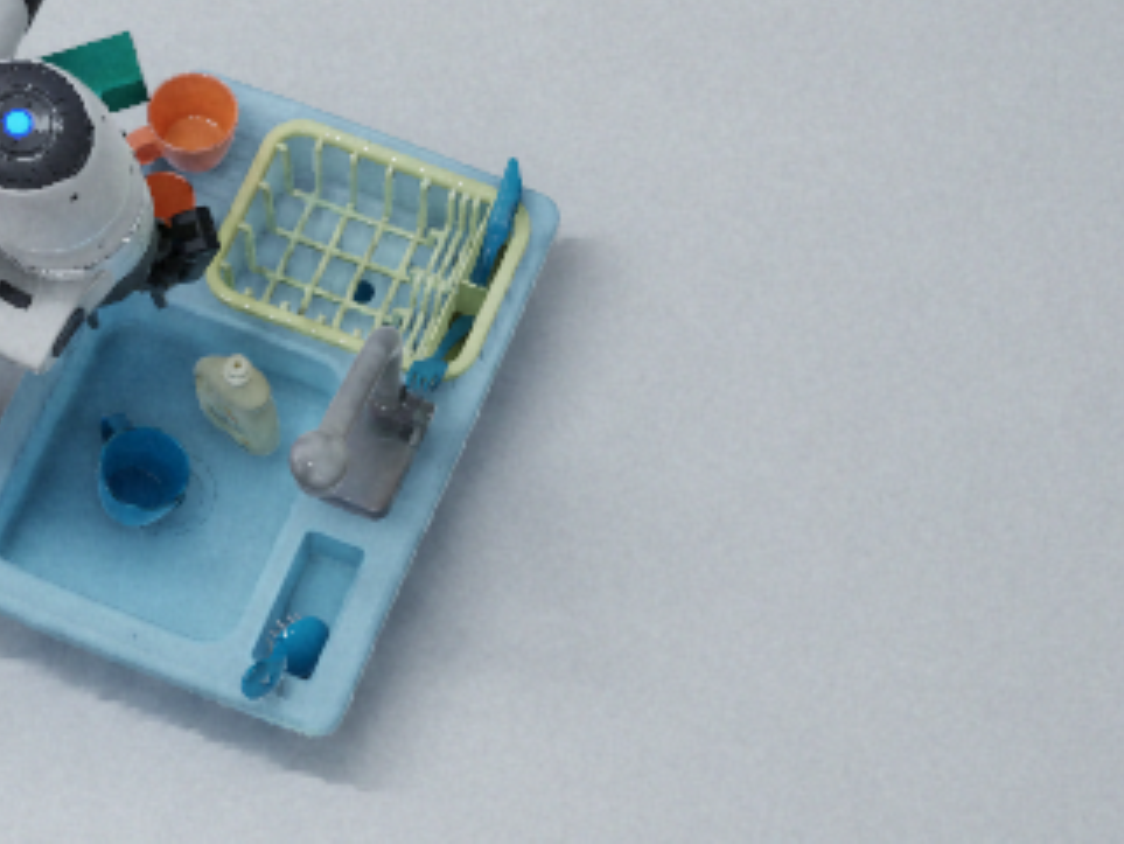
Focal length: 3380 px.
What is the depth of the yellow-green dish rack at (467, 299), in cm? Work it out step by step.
True size ≈ 18.4 cm
Edges: (235, 199), (503, 300)
Size in the image = √((503 − 235)² + (300 − 199)²) = 286 px
Depth = focal length × true size / size in the image = 3380 × 18.4 / 286 = 217.5 cm
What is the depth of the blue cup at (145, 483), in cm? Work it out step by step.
True size ≈ 6.5 cm
Edges: (145, 423), (145, 525)
Size in the image = 525 − 423 = 102 px
Depth = focal length × true size / size in the image = 3380 × 6.5 / 102 = 215.4 cm
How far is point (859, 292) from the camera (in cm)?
226.5
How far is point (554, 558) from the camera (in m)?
2.168
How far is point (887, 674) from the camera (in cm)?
214.1
